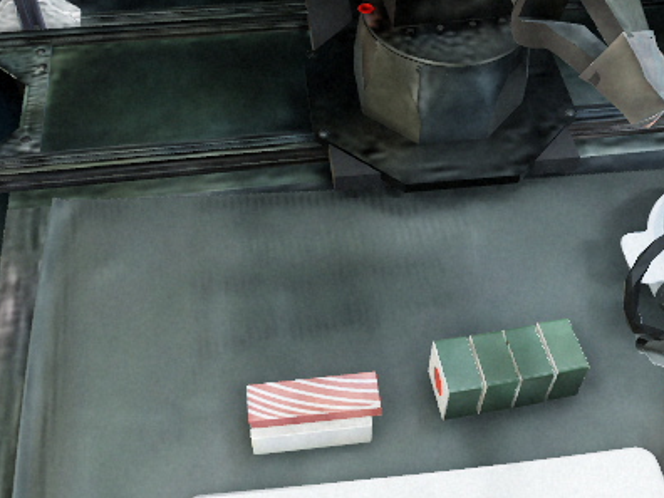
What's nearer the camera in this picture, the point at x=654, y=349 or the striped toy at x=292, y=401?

point at x=654, y=349

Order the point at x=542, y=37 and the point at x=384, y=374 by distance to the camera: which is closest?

point at x=542, y=37

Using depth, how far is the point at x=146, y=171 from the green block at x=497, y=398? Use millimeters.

314

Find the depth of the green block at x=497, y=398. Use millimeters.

527

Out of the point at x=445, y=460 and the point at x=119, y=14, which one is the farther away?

point at x=119, y=14

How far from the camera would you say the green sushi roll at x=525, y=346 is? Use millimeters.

530

